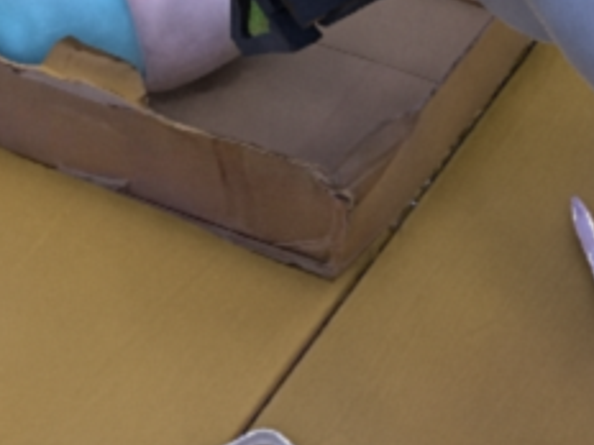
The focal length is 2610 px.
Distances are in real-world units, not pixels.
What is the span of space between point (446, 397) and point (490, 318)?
0.07m

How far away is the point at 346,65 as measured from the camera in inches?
63.35

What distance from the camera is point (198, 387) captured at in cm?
141.2

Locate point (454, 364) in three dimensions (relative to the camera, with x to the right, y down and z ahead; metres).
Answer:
(0.086, 0.078, 1.427)

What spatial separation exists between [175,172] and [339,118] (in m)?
0.13

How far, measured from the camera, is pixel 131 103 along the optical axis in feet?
4.81

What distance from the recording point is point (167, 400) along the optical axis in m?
1.41

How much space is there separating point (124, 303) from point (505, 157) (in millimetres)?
257

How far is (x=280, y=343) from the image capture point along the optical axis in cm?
143.8

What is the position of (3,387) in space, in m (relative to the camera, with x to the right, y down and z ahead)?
(-0.158, 0.089, 1.411)

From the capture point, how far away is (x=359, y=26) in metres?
1.65

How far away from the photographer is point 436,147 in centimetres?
152.7

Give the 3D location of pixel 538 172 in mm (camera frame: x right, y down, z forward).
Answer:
(144, -30, 1549)

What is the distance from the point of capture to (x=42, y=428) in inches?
54.65

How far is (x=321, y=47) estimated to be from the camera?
5.325ft
